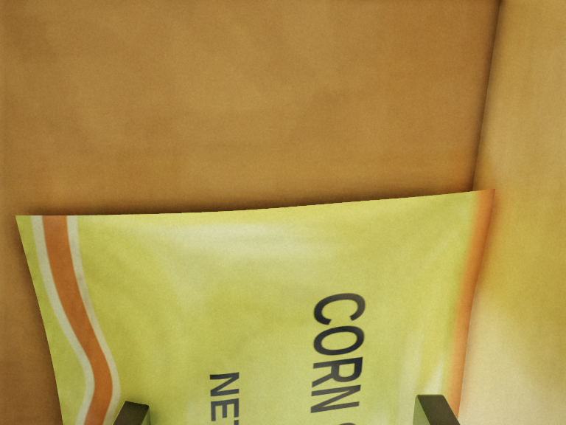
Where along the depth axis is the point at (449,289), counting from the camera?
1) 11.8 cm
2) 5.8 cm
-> 1
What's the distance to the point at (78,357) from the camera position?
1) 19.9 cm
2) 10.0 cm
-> 2
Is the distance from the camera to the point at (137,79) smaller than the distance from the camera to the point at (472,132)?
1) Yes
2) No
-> 1
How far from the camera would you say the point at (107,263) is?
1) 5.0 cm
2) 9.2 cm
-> 2
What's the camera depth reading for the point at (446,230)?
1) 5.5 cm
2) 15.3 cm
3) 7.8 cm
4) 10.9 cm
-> 4
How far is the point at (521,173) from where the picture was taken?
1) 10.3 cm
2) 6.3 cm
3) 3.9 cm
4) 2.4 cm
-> 1
